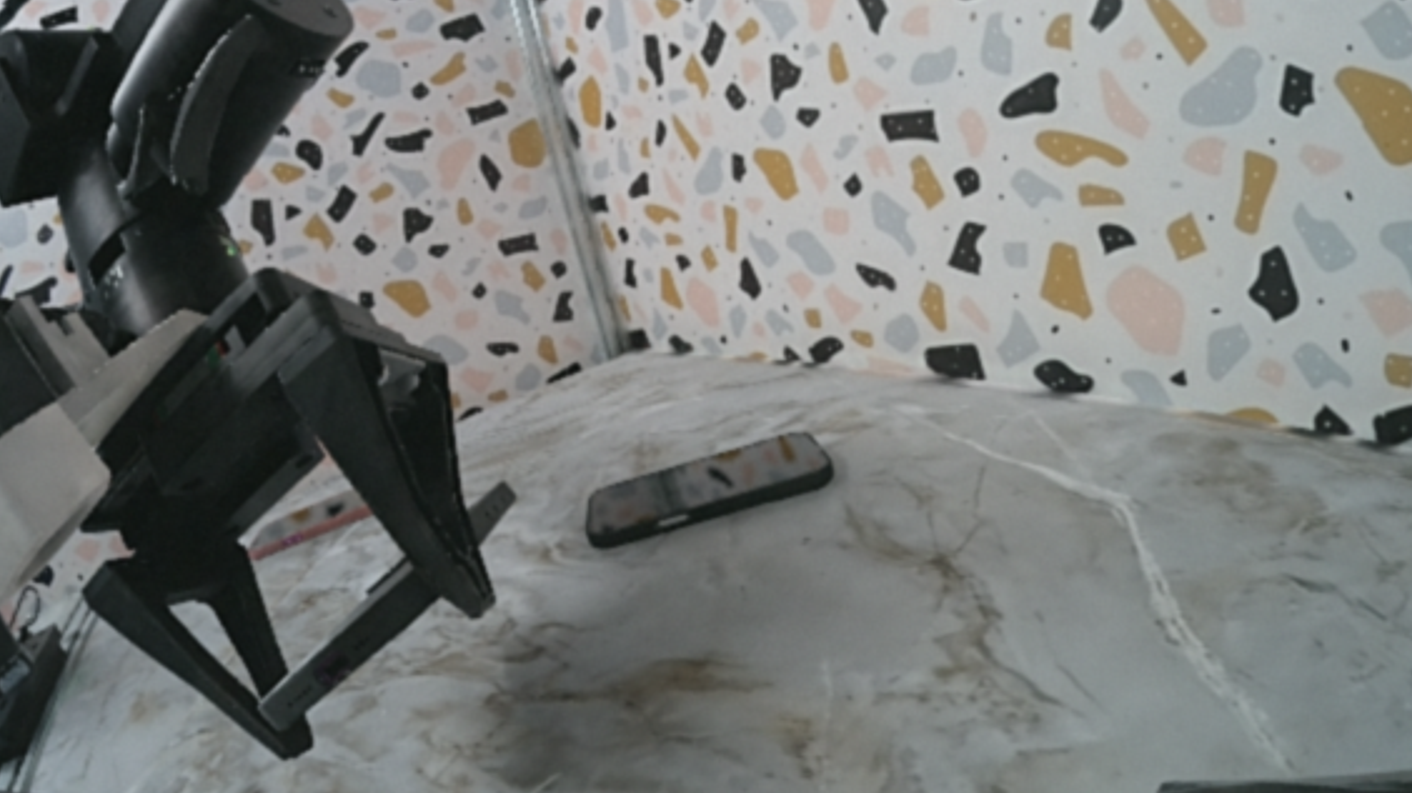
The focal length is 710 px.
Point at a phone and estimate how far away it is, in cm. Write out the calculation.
Position in the image: (719, 474)
Edge pixels: (591, 514), (818, 448)
Size in pixels = sqrt((818 - 591)^2 + (514 - 448)^2) = 236 px
Real size ≈ 14.6 cm
Depth = focal length * real size / size in pixels = 710 * 14.6 / 236 = 43.9 cm
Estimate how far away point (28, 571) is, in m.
0.09
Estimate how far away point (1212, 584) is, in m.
0.24
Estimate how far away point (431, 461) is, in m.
0.19
